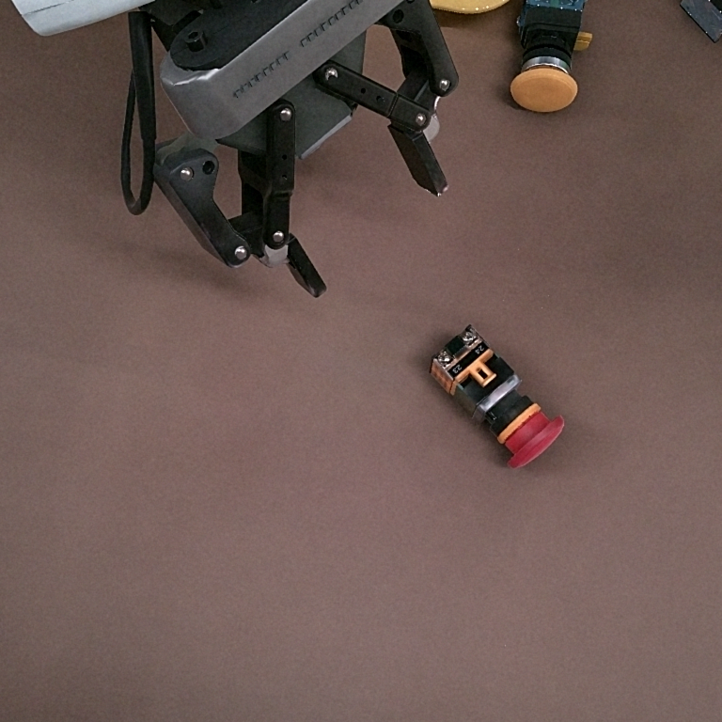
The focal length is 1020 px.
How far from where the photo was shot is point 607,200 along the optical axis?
2.008 feet

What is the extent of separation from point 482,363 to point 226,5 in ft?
0.876

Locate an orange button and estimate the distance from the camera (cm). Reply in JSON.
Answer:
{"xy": [553, 57], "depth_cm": 59.9}

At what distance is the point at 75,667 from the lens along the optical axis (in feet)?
1.795

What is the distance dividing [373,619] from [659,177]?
12.22 inches

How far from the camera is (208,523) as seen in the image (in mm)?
566

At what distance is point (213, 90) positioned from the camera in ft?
1.078

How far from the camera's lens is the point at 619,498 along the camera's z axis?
0.566 m

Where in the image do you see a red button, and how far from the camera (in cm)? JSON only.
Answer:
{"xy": [469, 378], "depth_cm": 55.3}

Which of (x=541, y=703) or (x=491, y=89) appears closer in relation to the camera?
(x=541, y=703)

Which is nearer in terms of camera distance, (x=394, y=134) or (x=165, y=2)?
(x=165, y=2)

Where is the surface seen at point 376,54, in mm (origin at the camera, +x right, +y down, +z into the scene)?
(10, -192, 639)

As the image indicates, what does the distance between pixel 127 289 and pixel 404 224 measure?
168 mm

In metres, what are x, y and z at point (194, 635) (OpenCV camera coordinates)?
(-0.090, 0.147, 0.551)

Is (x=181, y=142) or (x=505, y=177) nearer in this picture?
(x=181, y=142)

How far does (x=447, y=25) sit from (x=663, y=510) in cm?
32.4

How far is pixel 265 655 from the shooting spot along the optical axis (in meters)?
0.547

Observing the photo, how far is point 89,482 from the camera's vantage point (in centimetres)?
57.2

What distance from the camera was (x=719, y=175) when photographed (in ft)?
2.019
